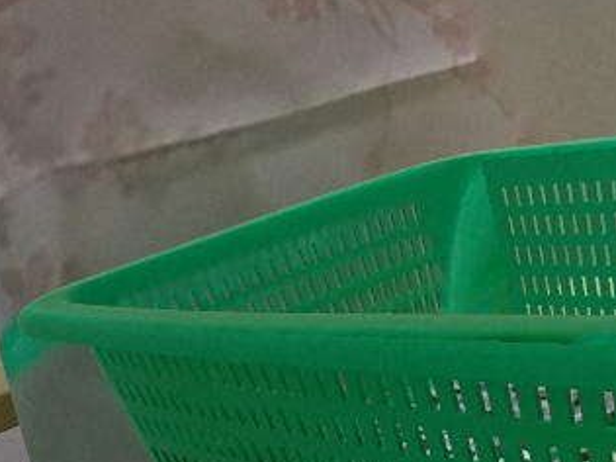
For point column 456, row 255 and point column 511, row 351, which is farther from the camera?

Point column 456, row 255.

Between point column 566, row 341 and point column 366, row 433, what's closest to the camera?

Point column 566, row 341.

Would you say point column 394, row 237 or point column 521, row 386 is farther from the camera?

Point column 394, row 237.

